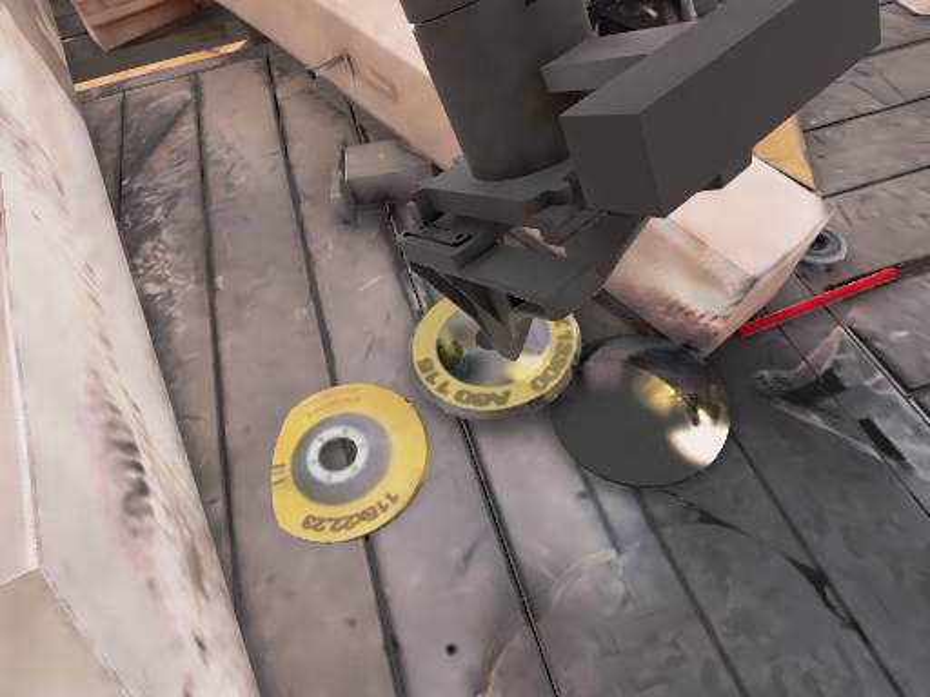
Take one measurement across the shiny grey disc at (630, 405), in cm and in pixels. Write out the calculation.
Physical size: about 9.2 cm
Edge pixels: (574, 373), (715, 455)
Size in the image = sqrt((715 - 574)^2 + (455 - 373)^2) = 163 px
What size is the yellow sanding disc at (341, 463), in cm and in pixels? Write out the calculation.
Physical size: about 9.5 cm
Edge pixels: (272, 463), (428, 463)
Size in the image = 428 - 272 = 156 px
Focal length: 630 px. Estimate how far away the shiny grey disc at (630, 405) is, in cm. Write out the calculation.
Distance = focal length * physical size / size in the image = 630 * 9.2 / 163 = 35.6 cm
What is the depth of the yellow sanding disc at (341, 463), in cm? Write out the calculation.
Distance = focal length * physical size / size in the image = 630 * 9.5 / 156 = 38.4 cm
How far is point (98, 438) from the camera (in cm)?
27.0
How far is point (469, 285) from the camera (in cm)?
26.9
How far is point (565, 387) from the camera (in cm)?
38.2
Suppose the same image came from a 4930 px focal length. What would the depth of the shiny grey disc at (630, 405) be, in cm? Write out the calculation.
Distance = focal length * physical size / size in the image = 4930 * 9.2 / 163 = 278.3 cm
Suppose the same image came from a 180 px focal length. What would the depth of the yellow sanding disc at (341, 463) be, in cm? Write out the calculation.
Distance = focal length * physical size / size in the image = 180 * 9.5 / 156 = 11.0 cm
